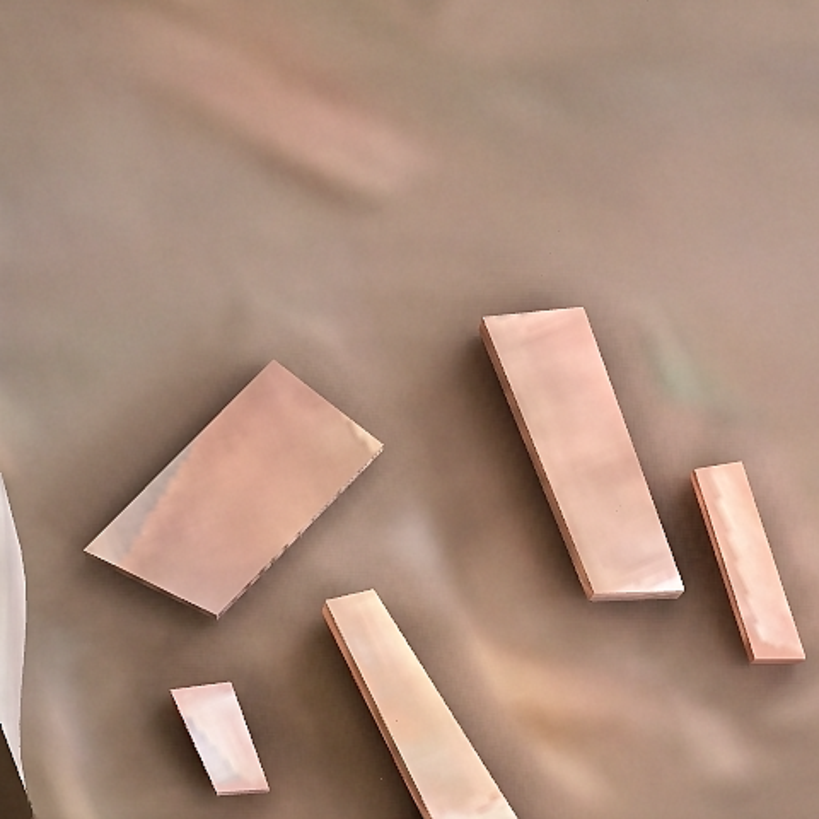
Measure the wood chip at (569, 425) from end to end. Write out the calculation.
Physical size ≈ 4.3 cm
Endpoints: (529, 312), (632, 600)
Size in pixels = √((632 - 529)² + (600 - 312)²) = 306 px
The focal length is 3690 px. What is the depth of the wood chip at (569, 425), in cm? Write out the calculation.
Depth = focal length · physical size / size in pixels = 3690 · 4.3 / 306 = 51.9 cm
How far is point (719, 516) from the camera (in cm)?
51.0
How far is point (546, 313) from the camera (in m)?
0.51
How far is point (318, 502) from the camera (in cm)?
50.6
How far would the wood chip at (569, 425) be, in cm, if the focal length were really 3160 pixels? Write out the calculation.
Depth = focal length · physical size / size in pixels = 3160 · 4.3 / 306 = 44.4 cm
